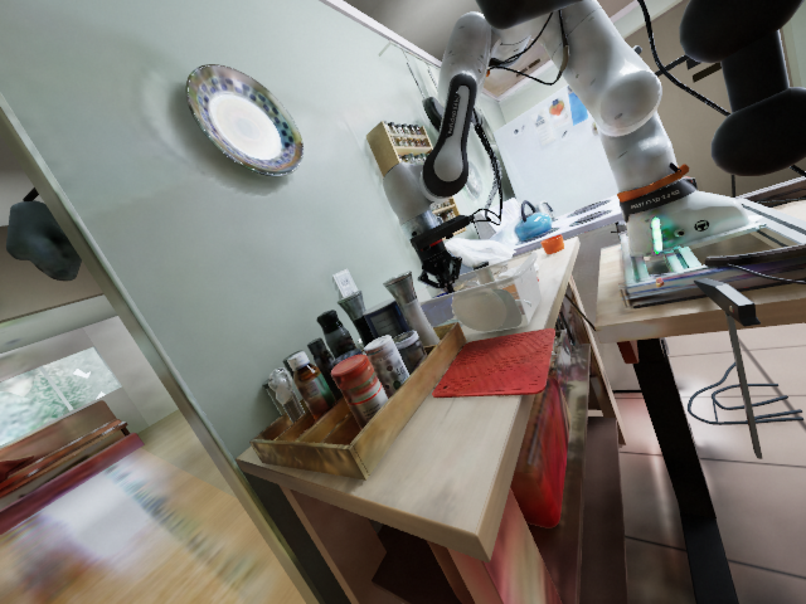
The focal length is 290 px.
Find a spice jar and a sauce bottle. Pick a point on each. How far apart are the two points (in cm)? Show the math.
Spice jar: pixel (363, 391), depth ≈ 40.7 cm
Sauce bottle: pixel (307, 378), depth ≈ 49.2 cm
Difference in the image plane ≈ 10.7 cm
Depth difference = 49.2 - 40.7 = 8.5 cm
Straight-line distance = sqrt(difference in the image plane^2 + depth difference^2) = sqrt(10.7^2 + 8.5^2) = 13.7 cm
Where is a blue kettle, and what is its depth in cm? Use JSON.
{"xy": [534, 224], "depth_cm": 149.3}
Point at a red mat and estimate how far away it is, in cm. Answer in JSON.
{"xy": [522, 365], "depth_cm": 44.6}
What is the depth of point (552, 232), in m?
1.461
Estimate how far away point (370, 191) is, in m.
1.109
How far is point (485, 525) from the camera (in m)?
0.254
